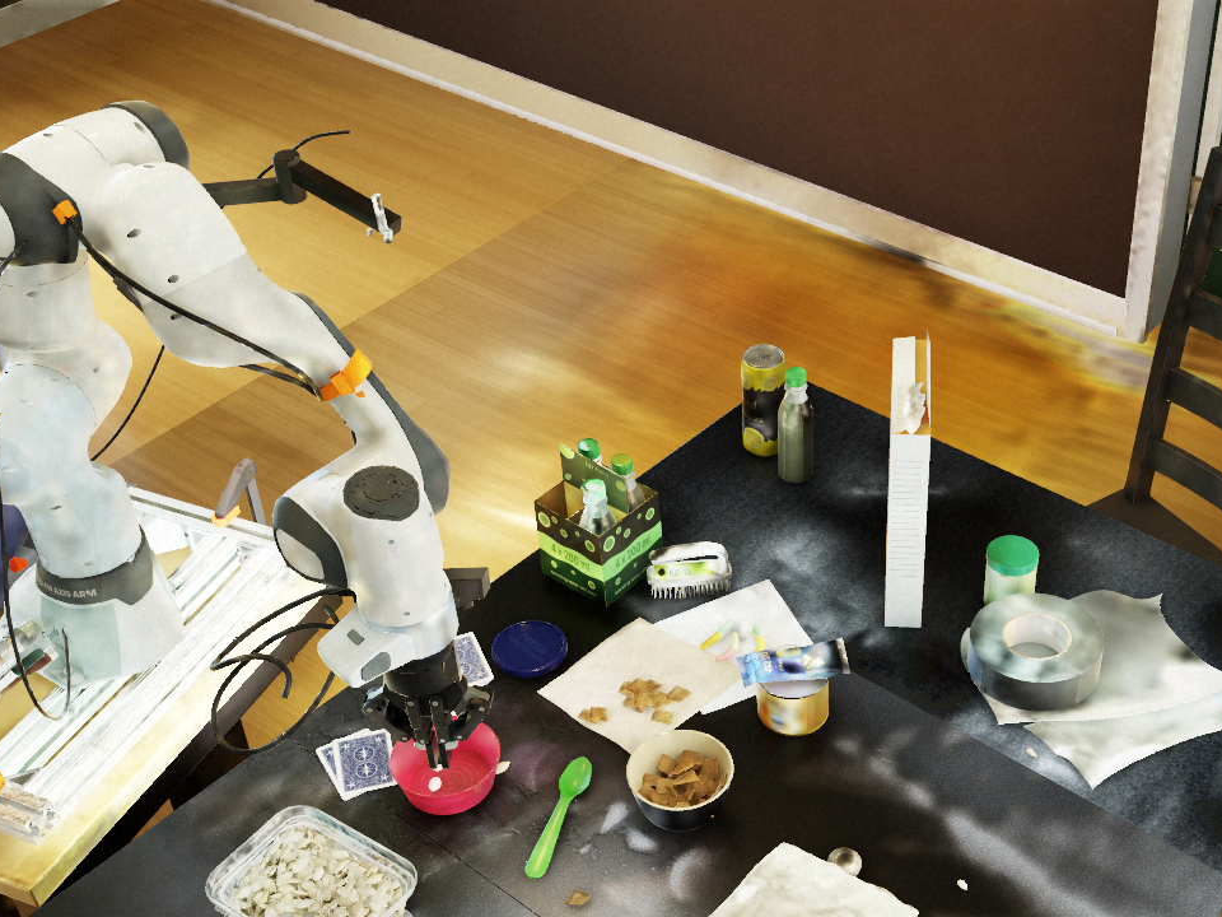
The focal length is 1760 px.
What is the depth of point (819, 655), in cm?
197.6
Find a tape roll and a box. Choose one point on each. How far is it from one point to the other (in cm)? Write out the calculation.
Tape roll: at (1080, 648), depth ~ 202.2 cm
Box: at (904, 578), depth ~ 208.0 cm
Offset in the image plane ~ 21.1 cm
Depth offset = 208.0 - 202.2 = 5.8 cm
Straight-line distance = sqrt(offset in the image plane**2 + depth offset**2) = sqrt(21.1**2 + 5.8**2) = 21.9 cm
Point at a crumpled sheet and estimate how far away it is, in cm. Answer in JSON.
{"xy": [1141, 661], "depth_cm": 207.2}
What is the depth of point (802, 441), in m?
2.310
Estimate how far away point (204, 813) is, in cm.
191.2
